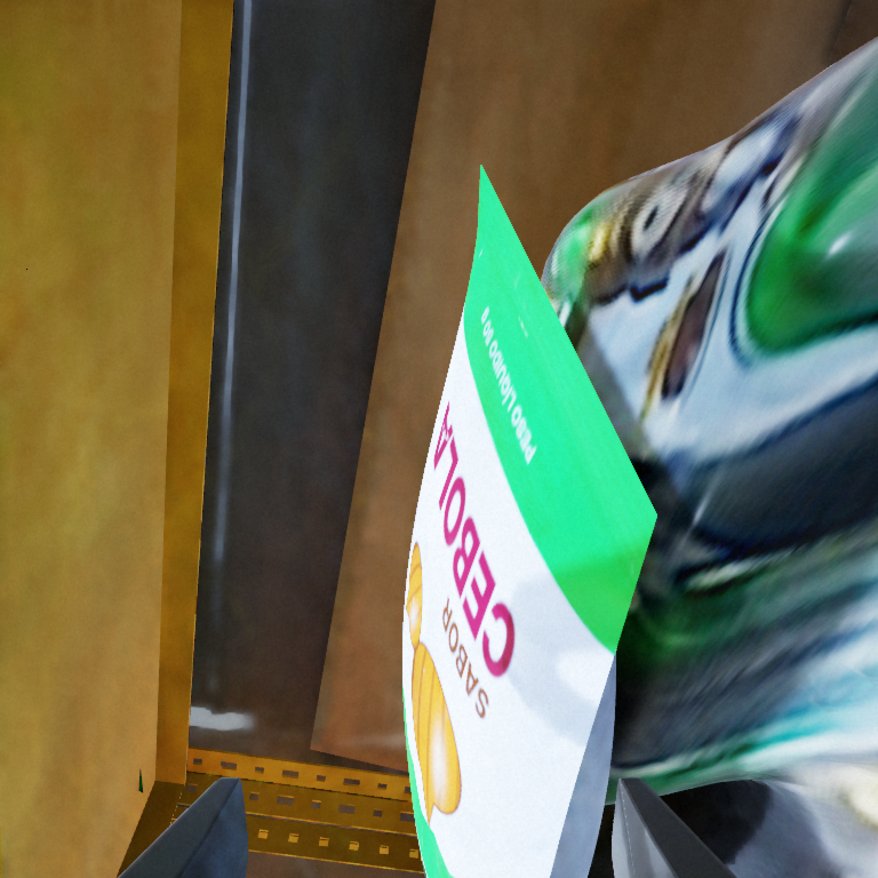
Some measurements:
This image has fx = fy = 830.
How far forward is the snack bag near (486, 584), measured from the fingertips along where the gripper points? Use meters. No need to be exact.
0.03 m
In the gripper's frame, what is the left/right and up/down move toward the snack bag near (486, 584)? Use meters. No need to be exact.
Right 0.01 m, then up 0.02 m
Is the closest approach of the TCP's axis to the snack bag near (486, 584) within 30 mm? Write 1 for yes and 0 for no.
1
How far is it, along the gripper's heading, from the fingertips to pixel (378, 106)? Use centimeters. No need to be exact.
40 cm
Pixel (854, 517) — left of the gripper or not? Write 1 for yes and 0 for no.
0
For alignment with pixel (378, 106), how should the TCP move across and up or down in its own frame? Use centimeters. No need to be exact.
Left 3 cm, then up 9 cm
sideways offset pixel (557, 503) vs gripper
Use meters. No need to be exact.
Right 0.02 m
